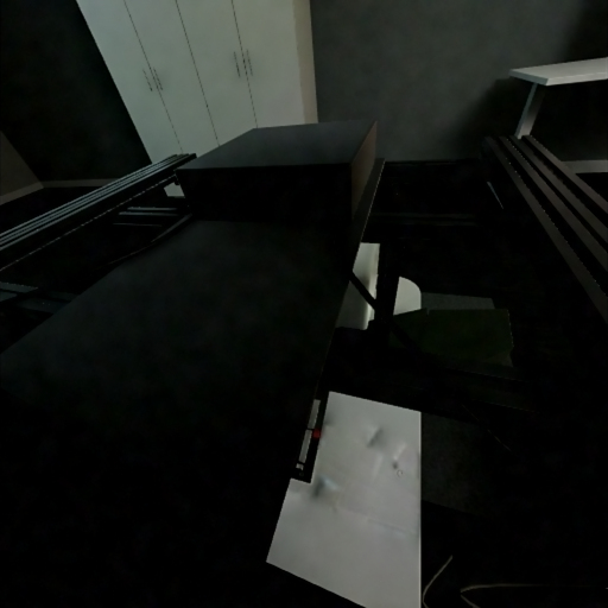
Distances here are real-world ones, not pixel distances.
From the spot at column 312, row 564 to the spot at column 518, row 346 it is 112.4 cm.
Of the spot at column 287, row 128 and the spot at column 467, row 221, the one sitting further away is the spot at column 287, row 128.
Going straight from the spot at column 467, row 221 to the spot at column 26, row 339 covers 46.8 cm.
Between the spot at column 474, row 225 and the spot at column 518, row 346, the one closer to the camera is the spot at column 474, row 225.
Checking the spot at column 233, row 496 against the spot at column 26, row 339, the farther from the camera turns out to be the spot at column 26, row 339.
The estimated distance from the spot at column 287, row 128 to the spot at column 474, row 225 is 34.1 cm.
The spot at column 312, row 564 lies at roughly 32.8 cm from the camera.
